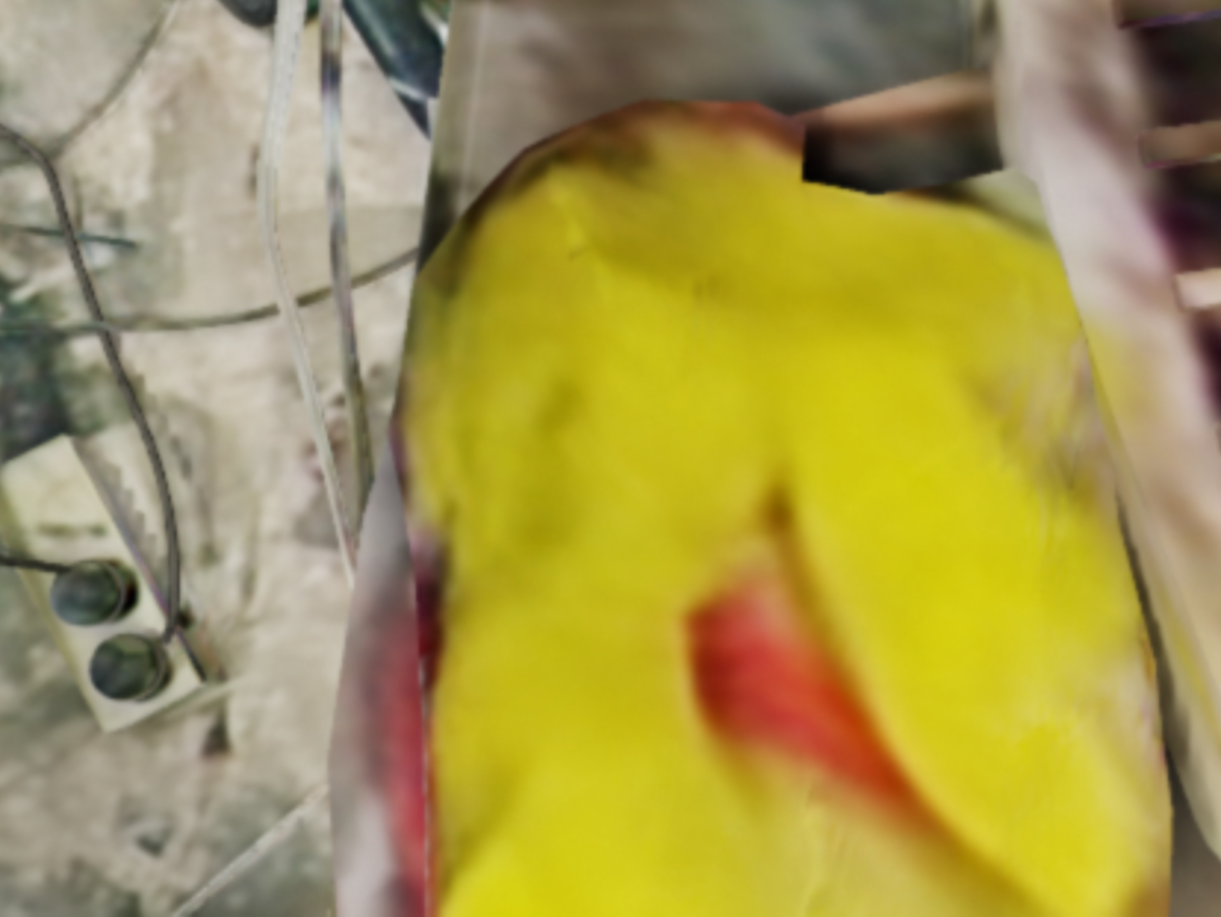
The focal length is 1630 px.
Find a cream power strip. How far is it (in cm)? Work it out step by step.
Location: (57, 490)
Endpoints: (21, 454), (157, 710)
Apparent size = √((157 − 21)² + (710 − 454)²) = 290 px
Real size ≈ 15.7 cm
Distance = focal length × real size / apparent size = 1630 × 15.7 / 290 = 88.2 cm
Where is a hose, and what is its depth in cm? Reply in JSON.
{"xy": [287, 66], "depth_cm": 71.0}
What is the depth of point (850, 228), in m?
0.222
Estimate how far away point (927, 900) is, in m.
0.197
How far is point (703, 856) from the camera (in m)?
0.191
